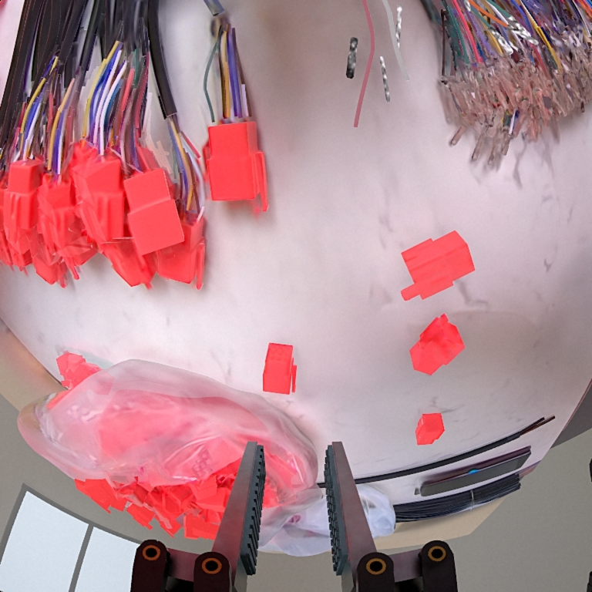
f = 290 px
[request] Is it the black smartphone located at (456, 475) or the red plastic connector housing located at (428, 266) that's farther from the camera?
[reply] That's the black smartphone.
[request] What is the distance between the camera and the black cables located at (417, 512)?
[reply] 398 mm from the camera.
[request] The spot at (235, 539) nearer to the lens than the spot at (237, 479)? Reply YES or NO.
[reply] YES
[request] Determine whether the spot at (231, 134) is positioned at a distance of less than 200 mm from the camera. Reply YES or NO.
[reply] YES
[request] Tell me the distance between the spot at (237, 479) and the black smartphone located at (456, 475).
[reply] Roughly 338 mm.
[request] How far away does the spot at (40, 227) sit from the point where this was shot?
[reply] Its depth is about 94 mm.
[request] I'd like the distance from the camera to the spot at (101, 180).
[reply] I'd say 76 mm.
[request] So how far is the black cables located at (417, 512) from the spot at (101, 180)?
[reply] Estimated: 623 mm.
